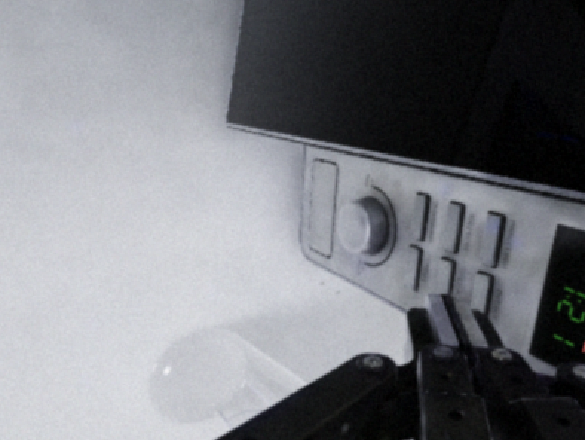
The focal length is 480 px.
relative depth pixel 161,133 wrt pixel 278,14	4 cm
pixel 167,76 distance to camera	28 cm
greater camera distance (pixel 567,427, pixel 24,223)	pixel 24,223
pixel 77,347 distance to camera	29 cm
pixel 34,333 z-depth	28 cm
